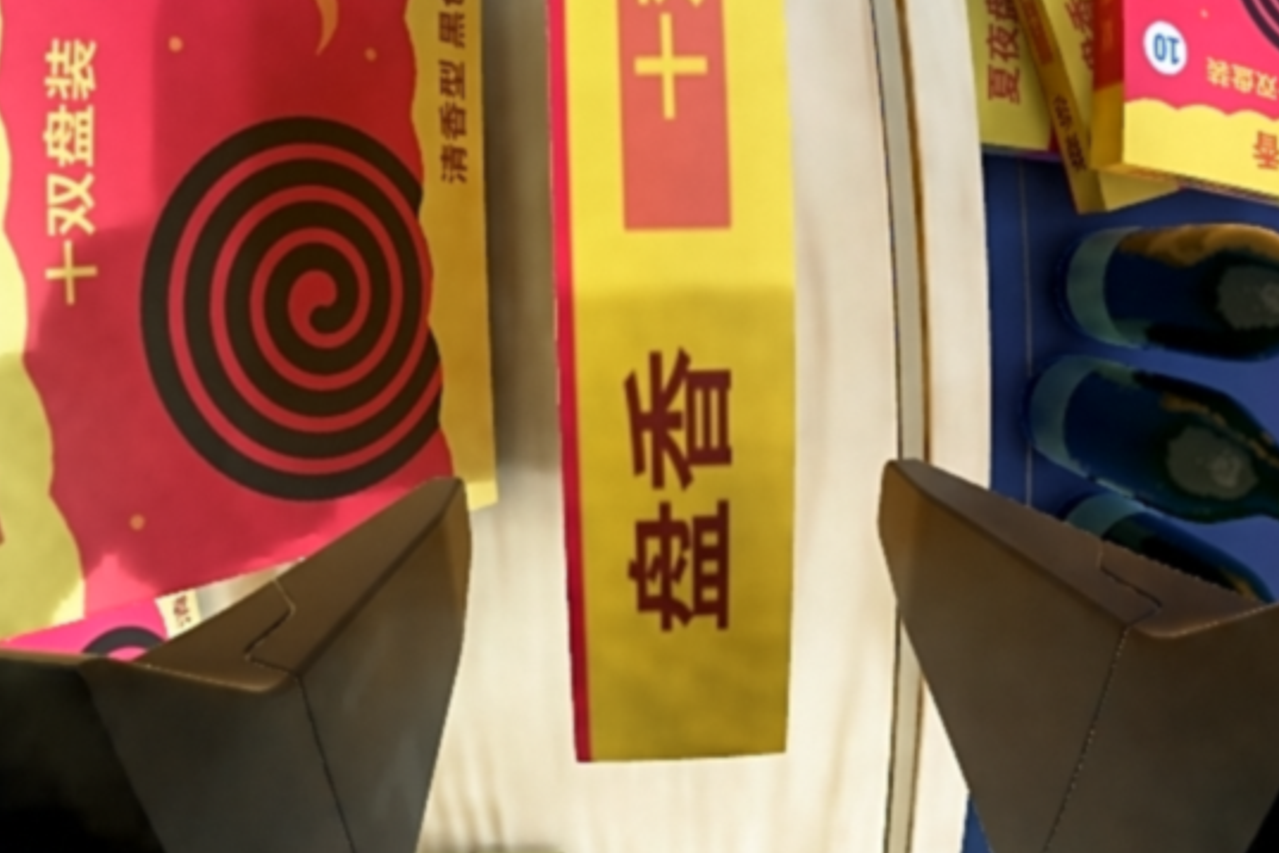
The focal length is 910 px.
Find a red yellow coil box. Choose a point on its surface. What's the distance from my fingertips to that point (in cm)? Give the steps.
Where the fingertips would meet: pixel (677, 510), depth ≈ 11.3 cm
Red yellow coil box: pixel (689, 489), depth ≈ 8.7 cm
Forward = object depth - fingertip depth = 8.7 - 11.3 = -2.6 cm
Right of the fingertips ≈ -0.1 cm
Down from the fingertips ≈ -0.5 cm
Total distance = √(forward² + right² + down²) = √((-2.6)² + (-0.1)² + (-0.5)²) = 2.6 cm
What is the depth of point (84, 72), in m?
0.126
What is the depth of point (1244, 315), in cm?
20.9
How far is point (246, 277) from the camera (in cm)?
15.6
